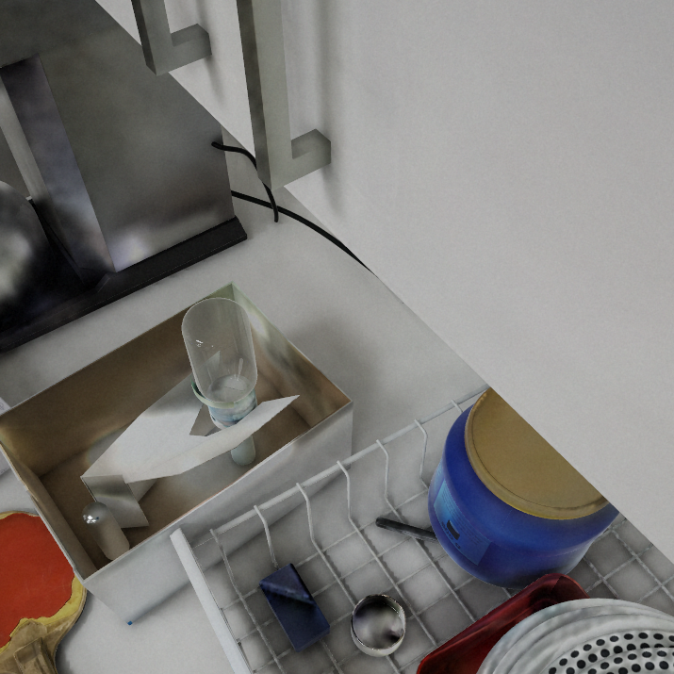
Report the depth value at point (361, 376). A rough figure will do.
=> 90 centimetres
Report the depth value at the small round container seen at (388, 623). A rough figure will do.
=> 71 centimetres
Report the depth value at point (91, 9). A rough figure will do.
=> 72 centimetres
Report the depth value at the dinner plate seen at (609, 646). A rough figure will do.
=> 62 centimetres
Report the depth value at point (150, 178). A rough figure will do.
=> 89 centimetres
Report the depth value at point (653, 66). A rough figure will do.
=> 19 centimetres
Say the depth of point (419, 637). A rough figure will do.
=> 71 centimetres
